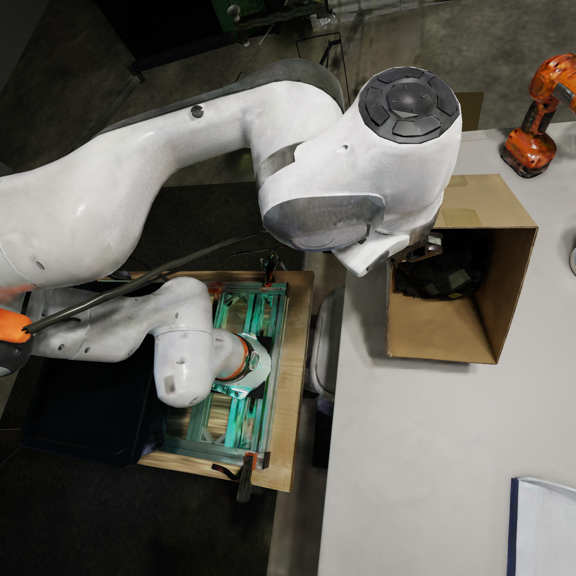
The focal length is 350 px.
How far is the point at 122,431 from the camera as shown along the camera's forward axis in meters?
0.869

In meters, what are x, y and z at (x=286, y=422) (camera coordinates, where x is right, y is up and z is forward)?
(-0.004, -0.364, 0.943)

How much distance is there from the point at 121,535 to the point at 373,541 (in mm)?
1535

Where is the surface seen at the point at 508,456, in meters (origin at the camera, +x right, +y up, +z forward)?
(0.423, -0.323, 0.669)

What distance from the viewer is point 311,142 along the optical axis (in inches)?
11.03

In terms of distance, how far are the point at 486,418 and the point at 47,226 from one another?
79.1 centimetres

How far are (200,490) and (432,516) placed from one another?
1290mm

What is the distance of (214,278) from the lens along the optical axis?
117.1 cm

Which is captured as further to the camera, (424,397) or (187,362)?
(424,397)

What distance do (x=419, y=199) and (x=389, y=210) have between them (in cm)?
2.7

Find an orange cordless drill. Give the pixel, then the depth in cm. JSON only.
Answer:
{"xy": [528, 160], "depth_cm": 80.6}

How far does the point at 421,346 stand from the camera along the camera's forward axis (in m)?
0.679

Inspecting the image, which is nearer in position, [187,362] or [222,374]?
[187,362]

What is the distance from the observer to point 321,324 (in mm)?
1147

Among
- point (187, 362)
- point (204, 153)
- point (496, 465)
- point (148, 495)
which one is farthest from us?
point (148, 495)

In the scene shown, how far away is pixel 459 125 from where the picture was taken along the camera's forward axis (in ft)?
0.818

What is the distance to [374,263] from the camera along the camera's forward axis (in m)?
0.380

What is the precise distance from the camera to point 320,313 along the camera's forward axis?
3.781ft
